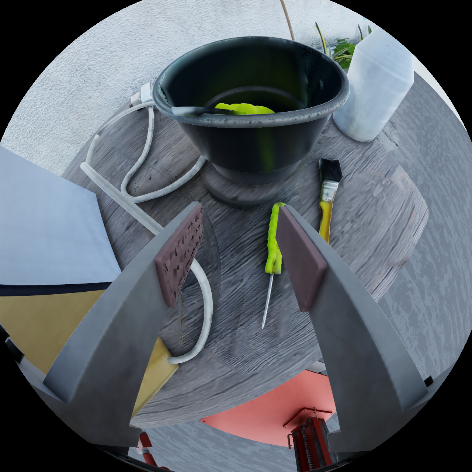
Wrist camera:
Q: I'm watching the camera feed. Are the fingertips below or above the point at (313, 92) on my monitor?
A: below
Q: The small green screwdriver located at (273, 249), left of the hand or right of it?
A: right
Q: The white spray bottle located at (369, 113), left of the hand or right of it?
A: right
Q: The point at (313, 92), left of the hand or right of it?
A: right
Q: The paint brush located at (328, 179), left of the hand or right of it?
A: right
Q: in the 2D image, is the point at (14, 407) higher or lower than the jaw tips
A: lower
